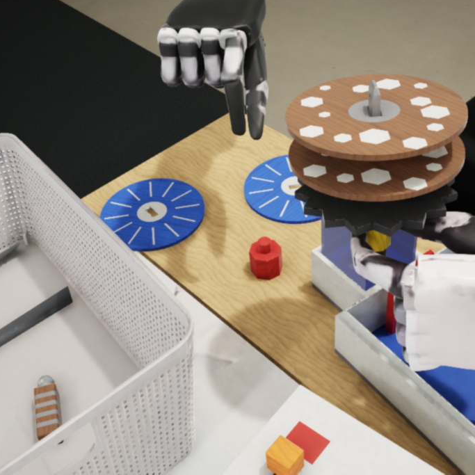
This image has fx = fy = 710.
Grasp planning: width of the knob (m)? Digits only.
0.029
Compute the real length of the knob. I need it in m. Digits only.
0.043
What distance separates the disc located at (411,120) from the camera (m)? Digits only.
0.434
